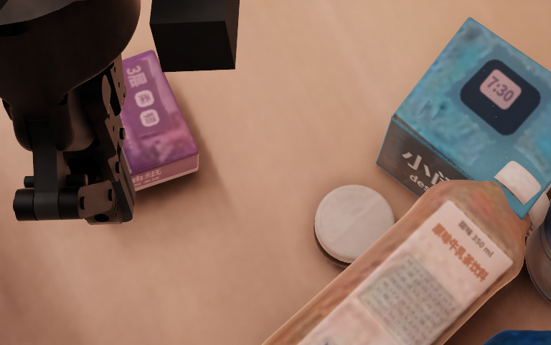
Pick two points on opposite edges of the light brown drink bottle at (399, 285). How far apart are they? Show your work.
Actual span ≈ 5.8 cm
Edge pixels: (366, 249), (449, 338)
Apparent span = sqrt((449 - 366)^2 + (338 - 249)^2) = 122 px
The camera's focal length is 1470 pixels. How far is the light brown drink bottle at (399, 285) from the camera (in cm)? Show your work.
Depth = focal length * actual span / apparent span = 1470 * 5.8 / 122 = 69.9 cm
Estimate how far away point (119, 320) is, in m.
0.755
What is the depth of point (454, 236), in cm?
70.8
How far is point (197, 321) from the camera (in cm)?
75.8
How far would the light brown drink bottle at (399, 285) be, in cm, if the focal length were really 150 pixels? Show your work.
Depth = focal length * actual span / apparent span = 150 * 5.8 / 122 = 7.1 cm
